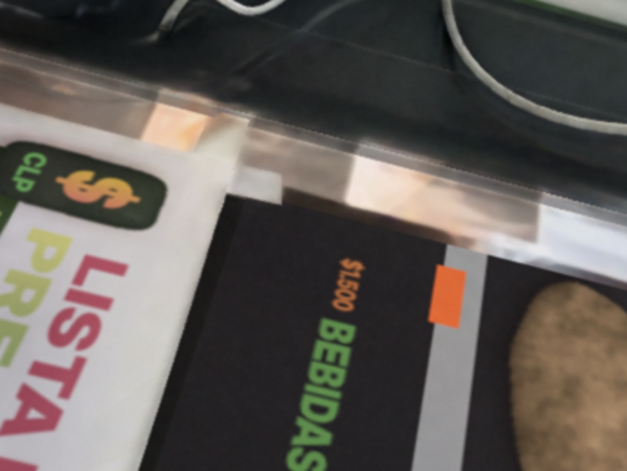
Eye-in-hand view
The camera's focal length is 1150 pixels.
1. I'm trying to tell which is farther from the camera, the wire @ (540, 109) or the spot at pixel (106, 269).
the wire @ (540, 109)
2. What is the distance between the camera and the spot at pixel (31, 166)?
~534 millimeters
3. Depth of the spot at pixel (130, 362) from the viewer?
~470 millimeters
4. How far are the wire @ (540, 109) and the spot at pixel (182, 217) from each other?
~191 millimeters
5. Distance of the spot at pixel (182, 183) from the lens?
~539 millimeters
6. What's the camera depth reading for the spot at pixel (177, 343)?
~479 millimeters
